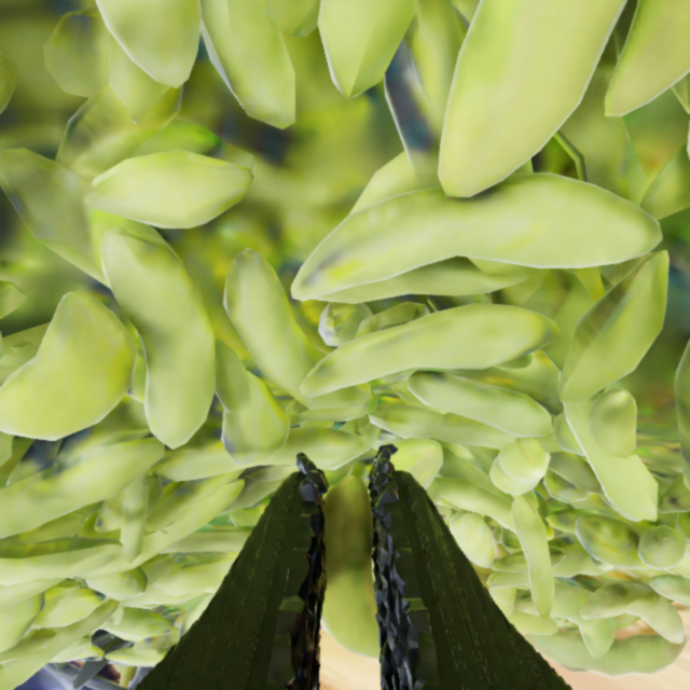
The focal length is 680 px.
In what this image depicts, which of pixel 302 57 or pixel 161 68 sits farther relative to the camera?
pixel 302 57

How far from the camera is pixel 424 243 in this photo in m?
0.080

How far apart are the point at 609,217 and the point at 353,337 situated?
1.95 inches

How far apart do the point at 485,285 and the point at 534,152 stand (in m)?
0.024

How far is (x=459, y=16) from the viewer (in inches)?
3.17

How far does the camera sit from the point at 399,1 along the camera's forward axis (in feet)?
0.230

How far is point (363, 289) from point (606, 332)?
0.111ft

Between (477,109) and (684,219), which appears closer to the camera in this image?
(477,109)

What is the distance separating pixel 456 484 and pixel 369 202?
0.295ft

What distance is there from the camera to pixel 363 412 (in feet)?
0.507

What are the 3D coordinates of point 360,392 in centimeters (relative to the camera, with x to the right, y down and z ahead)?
(0.3, 1.0, 14.0)

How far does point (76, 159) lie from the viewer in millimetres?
93

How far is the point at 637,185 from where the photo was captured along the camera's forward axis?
0.303ft

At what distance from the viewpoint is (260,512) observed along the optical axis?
214mm

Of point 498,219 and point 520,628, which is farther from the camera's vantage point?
point 520,628

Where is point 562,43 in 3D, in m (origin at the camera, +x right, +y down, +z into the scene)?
(0.020, -0.028, 0.064)

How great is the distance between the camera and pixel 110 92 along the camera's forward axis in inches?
3.43

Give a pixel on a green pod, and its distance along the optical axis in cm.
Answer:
(57,400), 9.8 cm
